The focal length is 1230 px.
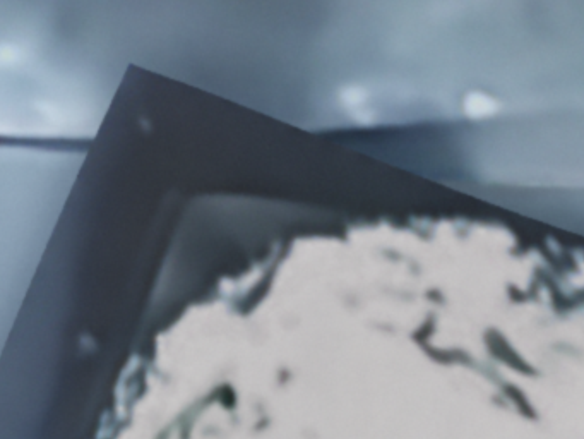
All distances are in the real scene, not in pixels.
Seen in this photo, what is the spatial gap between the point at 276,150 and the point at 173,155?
0.025 m

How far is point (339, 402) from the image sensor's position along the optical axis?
0.936 feet

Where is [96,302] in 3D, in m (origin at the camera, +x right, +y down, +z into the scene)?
(-0.048, 0.020, 0.298)

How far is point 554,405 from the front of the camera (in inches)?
11.37

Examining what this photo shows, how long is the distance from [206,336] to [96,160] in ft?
0.164

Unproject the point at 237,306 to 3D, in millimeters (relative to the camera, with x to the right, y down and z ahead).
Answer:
(-13, 21, 296)

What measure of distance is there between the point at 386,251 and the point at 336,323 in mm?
21

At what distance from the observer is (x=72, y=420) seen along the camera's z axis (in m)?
0.297

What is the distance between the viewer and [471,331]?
293mm

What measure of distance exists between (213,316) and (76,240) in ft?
0.124

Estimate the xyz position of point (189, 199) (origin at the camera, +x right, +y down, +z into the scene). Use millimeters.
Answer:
(-25, -5, 295)

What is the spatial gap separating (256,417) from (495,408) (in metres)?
0.056

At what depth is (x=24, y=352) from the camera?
298 millimetres

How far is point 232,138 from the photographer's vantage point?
293mm

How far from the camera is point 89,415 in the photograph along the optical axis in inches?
11.69

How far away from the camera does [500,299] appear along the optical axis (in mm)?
295

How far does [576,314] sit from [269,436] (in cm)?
7.9

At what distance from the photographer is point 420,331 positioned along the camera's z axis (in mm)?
292
